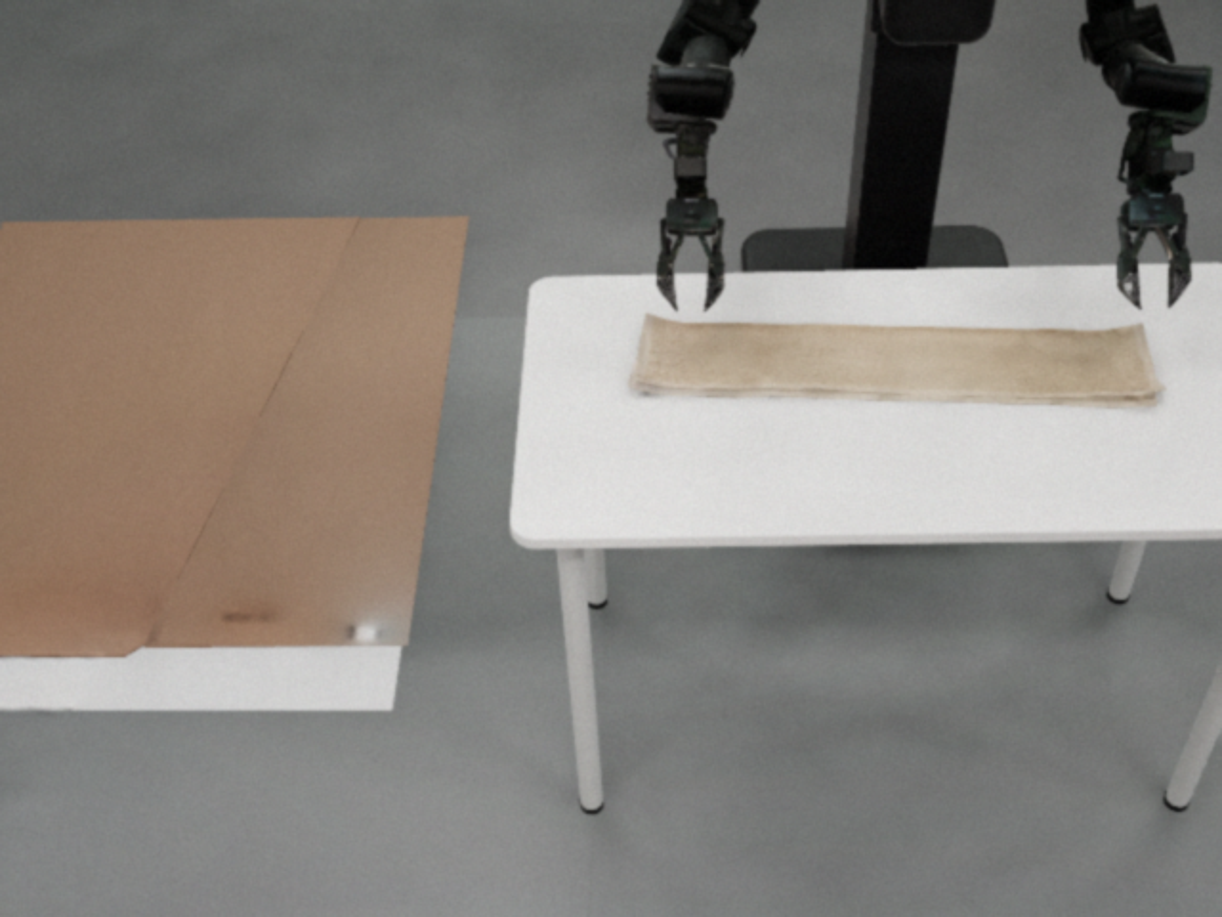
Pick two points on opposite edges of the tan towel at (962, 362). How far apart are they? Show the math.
Real size ≈ 78.8 cm
Edge pixels: (638, 356), (1153, 366)
Apparent size = √((1153 − 638)² + (366 − 356)²) = 515 px
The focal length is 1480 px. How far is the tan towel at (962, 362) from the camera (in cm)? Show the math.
Distance = focal length × real size ÷ apparent size = 1480 × 78.8 ÷ 515 = 226.5 cm
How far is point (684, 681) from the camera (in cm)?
286.2
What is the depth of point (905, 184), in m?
2.878
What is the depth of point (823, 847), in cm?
260.8
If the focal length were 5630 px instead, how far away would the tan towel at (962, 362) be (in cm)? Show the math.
Distance = focal length × real size ÷ apparent size = 5630 × 78.8 ÷ 515 = 861.4 cm
